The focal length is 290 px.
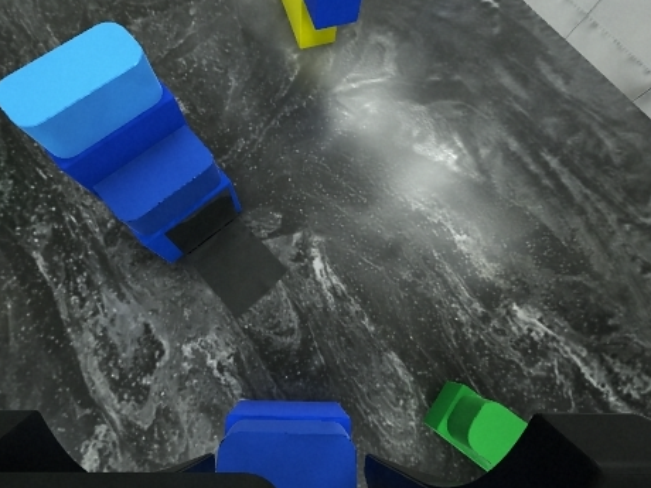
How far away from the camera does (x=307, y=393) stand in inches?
6.75

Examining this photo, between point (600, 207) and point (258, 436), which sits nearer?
point (258, 436)

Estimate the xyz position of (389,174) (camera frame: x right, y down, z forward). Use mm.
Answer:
(46, -49, 234)

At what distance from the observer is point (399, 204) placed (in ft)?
0.743

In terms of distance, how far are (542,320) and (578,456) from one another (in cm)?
20.2

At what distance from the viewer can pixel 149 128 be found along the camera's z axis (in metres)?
0.144

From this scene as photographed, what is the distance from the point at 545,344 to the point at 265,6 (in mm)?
352

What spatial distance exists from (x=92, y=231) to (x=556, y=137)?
1.196 feet

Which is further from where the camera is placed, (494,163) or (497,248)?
(494,163)

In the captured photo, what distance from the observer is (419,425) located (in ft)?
0.571

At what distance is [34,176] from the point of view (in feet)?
0.648

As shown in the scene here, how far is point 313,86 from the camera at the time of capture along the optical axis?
254mm

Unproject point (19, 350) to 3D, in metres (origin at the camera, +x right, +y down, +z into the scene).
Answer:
(-0.198, 0.069, 0.156)

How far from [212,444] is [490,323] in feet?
0.650

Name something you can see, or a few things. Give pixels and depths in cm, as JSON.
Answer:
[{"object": "big blue toy block", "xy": [166, 193], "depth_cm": 14.5}, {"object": "yellow toy block", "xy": [297, 16], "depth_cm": 25.0}]

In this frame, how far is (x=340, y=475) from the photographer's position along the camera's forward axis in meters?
0.111

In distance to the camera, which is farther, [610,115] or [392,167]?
[610,115]

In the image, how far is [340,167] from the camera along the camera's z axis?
231 mm
